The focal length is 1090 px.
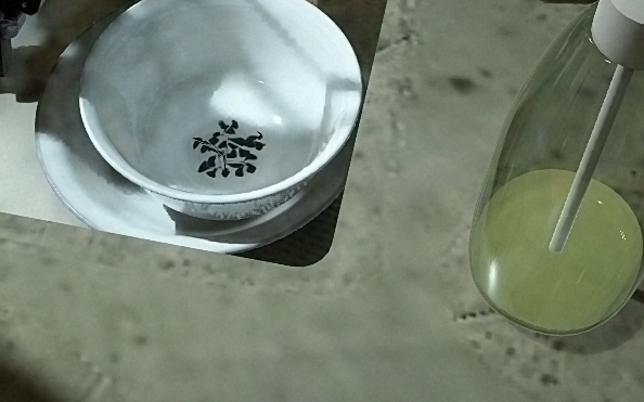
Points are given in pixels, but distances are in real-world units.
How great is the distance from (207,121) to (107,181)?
0.227 ft

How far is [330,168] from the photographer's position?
57.2 centimetres

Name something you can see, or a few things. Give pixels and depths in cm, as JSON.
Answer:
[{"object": "soap dispenser", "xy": [551, 168], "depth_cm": 32.7}, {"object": "white bowl", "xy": [196, 122], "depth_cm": 62.5}]

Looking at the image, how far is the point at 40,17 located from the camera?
0.683m

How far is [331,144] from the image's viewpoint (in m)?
0.548

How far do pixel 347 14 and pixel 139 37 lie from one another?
0.490 ft

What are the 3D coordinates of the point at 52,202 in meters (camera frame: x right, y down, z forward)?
(-0.152, 0.001, 0.608)

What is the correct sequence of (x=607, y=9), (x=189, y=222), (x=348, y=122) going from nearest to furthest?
1. (x=607, y=9)
2. (x=348, y=122)
3. (x=189, y=222)

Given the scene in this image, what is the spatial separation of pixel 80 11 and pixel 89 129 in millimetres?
168

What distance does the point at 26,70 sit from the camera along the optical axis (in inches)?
25.97

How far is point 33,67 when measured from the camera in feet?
2.169

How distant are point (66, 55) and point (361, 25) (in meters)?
0.186

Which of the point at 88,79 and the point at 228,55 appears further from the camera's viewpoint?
the point at 228,55

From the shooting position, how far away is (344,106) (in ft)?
1.855

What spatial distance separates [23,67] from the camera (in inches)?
26.02

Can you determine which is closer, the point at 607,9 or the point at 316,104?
the point at 607,9

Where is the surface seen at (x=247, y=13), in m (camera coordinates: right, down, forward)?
(-0.042, -0.105, 0.608)

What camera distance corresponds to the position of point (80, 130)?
1.966 ft
